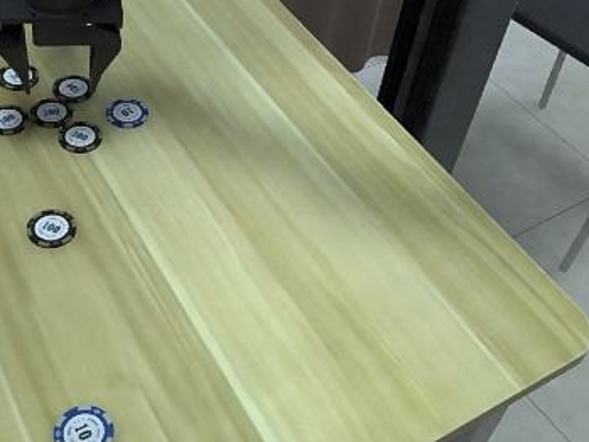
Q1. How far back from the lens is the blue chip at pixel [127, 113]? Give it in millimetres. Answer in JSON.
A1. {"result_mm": 802}

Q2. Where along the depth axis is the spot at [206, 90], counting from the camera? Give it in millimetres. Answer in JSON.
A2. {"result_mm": 847}

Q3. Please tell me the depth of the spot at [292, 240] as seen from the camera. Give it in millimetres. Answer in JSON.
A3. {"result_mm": 730}

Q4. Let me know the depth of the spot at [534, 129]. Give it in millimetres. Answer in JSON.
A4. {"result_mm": 2071}

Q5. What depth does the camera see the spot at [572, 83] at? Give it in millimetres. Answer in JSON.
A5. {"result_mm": 2223}

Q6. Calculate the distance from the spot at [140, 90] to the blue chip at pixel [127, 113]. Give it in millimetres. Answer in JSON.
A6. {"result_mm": 42}

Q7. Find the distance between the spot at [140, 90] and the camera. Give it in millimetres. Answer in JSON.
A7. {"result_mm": 833}

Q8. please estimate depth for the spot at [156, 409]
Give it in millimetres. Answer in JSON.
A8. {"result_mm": 607}

